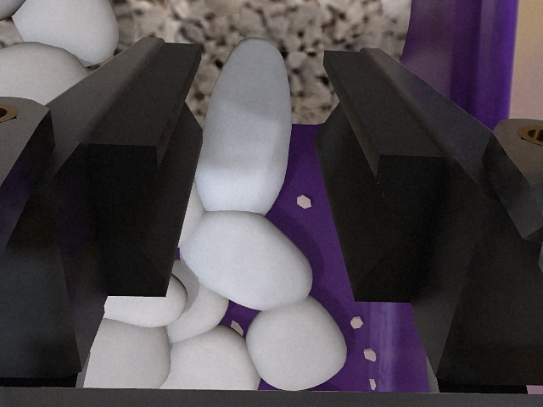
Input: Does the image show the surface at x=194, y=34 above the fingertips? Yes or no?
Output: Yes
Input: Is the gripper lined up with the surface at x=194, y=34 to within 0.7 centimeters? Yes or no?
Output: No
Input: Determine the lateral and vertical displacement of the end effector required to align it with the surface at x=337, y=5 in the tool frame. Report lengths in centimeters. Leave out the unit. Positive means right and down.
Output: 1.8, -1.7
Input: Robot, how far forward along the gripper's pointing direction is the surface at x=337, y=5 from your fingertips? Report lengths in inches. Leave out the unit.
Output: 0.6
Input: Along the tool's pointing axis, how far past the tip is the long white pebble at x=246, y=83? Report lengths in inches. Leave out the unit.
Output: 0.2
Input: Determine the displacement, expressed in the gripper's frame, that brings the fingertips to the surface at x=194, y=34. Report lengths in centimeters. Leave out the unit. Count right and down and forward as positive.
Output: -1.5, -1.0, 1.8
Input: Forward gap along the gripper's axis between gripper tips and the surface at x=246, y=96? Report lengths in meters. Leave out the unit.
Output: 0.005
